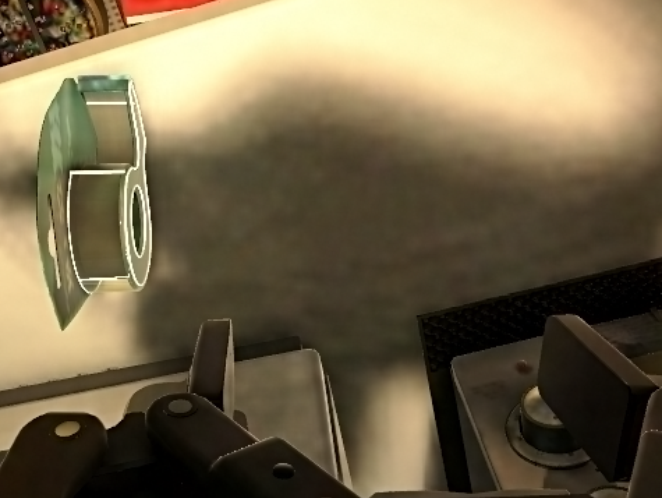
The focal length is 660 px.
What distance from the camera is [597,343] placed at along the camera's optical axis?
147 millimetres

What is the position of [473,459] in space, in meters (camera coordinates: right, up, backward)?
(0.082, -0.124, -0.392)

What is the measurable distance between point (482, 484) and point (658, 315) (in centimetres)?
13.2

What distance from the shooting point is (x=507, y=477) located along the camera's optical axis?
0.993ft

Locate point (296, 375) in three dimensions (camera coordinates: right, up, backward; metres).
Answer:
(-0.019, -0.066, -0.341)

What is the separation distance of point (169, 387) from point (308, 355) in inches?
9.12

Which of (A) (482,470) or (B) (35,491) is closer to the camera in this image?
(B) (35,491)

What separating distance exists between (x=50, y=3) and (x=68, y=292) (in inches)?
10.62

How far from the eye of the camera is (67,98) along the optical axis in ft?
0.861

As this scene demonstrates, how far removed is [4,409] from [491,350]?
0.897ft

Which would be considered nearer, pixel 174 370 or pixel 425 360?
pixel 174 370

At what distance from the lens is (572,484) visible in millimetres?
294

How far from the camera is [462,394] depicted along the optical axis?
0.356m

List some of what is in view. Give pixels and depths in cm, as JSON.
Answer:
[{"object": "green tape dispenser", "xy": [110, 212], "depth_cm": 25.7}]

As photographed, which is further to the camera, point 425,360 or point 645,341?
point 425,360

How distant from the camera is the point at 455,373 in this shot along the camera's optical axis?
1.190 feet

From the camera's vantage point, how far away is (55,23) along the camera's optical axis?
44.0cm

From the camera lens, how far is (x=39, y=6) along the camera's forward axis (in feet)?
1.417
